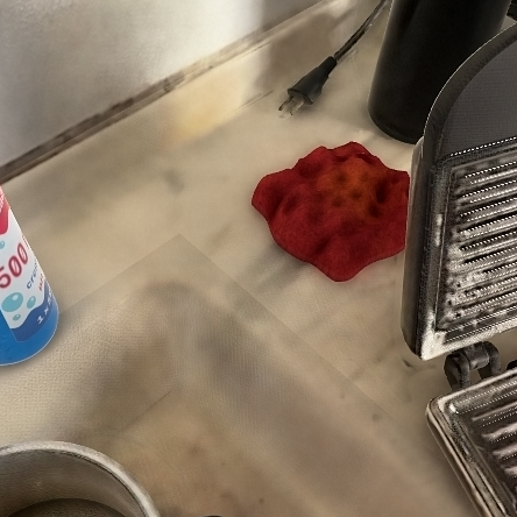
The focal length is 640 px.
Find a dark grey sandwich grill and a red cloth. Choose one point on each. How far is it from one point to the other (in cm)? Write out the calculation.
Dark grey sandwich grill: pixel (481, 234), depth ≈ 34.7 cm
Red cloth: pixel (344, 196), depth ≈ 48.9 cm
Offset in the image plane ≈ 7.2 cm
Depth offset = 48.9 - 34.7 = 14.2 cm
Distance = sqrt(offset in the image plane^2 + depth offset^2) = sqrt(7.2^2 + 14.2^2) = 15.9 cm
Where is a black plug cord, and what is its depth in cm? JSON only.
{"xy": [311, 90], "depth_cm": 56.3}
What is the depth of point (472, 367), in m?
0.39
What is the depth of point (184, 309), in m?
0.49
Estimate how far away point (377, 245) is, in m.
0.48
